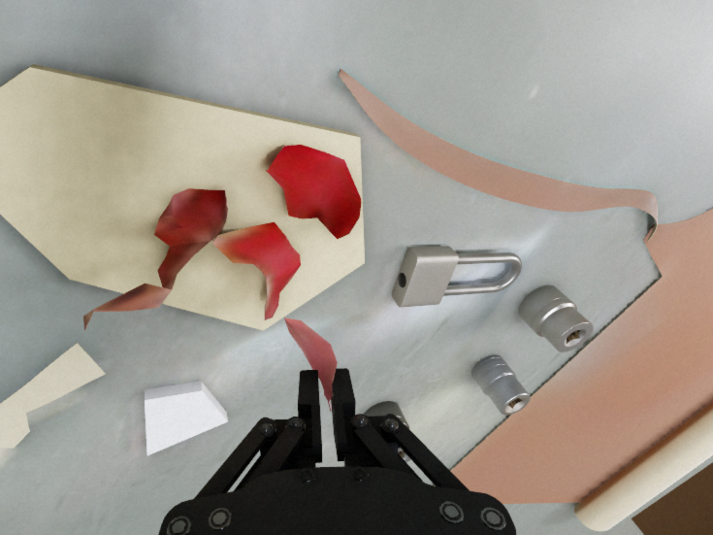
Does the silver metal cylinder at (500, 384) appear deeper in the image than the terracotta-pink sheet at (692, 397)? Reply YES or NO.
NO
Tell me the distance from the viewpoint to the pinkish-red scrap at (307, 343).
about 173 mm
Are the camera and the point at (223, 384) separated by more than 200 mm? Reply YES or NO.
YES
The terracotta-pink sheet at (692, 397) and the pinkish-red scrap at (307, 343): distance?
about 772 mm
Which of these two is further from the camera: the point at (425, 520), the point at (477, 448)?
the point at (477, 448)
